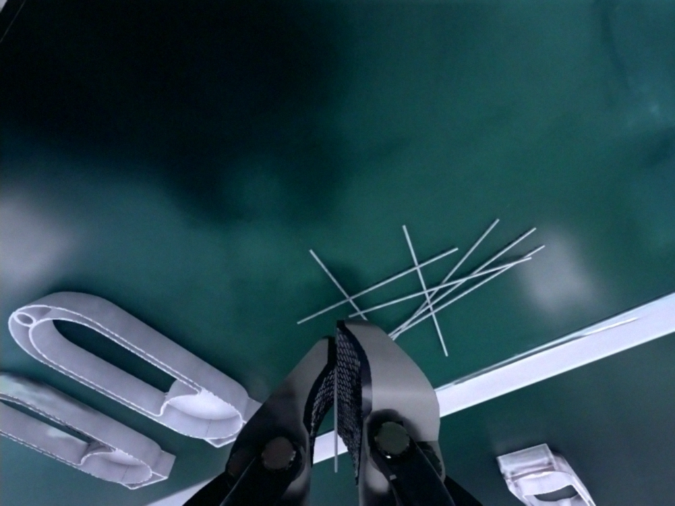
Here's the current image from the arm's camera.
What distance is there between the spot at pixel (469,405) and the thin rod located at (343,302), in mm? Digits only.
151
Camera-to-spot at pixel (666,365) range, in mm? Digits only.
245
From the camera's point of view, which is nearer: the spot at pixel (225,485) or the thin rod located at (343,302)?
spot at pixel (225,485)
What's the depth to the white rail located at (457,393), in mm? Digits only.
246
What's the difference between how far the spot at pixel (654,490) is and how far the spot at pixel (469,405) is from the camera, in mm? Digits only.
121
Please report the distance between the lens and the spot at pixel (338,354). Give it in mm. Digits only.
101
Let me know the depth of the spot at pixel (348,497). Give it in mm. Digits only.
388
